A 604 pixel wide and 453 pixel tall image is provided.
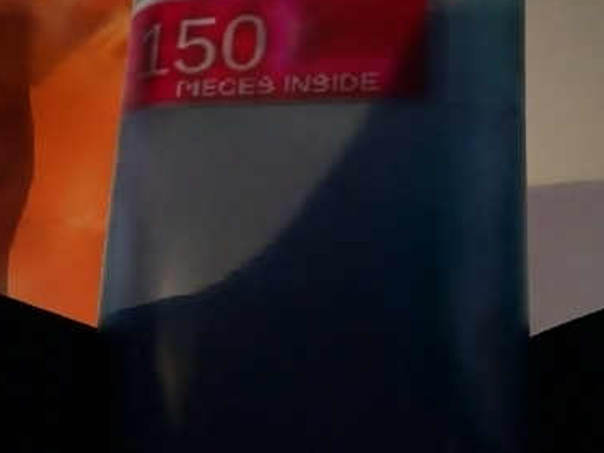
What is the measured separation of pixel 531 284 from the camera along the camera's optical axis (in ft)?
0.685

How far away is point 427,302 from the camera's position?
0.060 m

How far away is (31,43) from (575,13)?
175mm

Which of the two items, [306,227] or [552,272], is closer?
[306,227]

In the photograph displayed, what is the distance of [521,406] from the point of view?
6.1 centimetres

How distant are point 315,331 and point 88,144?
0.200 metres

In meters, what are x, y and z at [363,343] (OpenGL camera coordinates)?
(0.005, -0.009, -0.060)

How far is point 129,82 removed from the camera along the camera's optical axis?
0.235ft

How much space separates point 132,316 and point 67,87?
20.3 centimetres

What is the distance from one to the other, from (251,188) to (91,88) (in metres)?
0.200

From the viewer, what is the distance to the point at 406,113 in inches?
2.46

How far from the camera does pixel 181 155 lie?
0.067 metres

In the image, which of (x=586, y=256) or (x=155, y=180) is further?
(x=586, y=256)

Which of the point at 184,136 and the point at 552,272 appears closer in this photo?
the point at 184,136

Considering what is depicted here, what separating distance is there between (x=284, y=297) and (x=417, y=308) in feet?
0.036

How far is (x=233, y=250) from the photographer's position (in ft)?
0.210

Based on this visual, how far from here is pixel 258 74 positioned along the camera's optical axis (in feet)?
0.217

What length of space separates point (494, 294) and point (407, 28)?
23 mm

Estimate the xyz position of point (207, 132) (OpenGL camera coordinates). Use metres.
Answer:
(-0.008, 0.008, -0.066)

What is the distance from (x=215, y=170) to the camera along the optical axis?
2.58 inches

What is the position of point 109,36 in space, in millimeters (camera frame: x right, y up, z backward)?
(-64, 63, -251)
